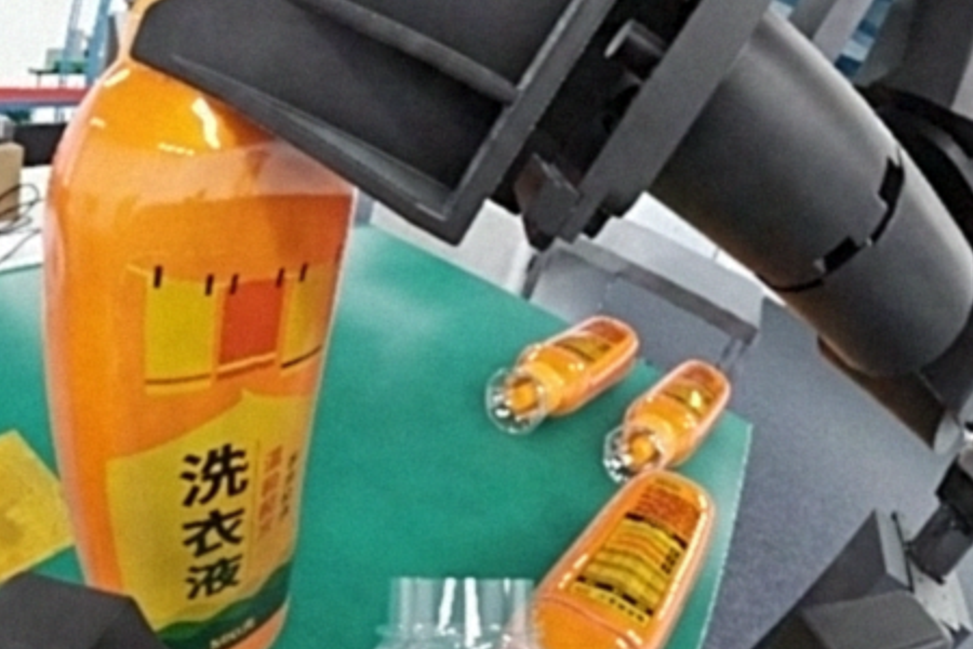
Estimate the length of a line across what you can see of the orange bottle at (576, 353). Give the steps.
Physical size ≈ 8.5 cm
Edge pixels: (563, 333), (602, 391)
Size in pixels = √((602 − 563)² + (391 − 333)²) = 70 px
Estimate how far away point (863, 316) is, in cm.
10.6
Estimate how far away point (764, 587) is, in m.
1.56
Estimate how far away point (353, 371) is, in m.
0.54
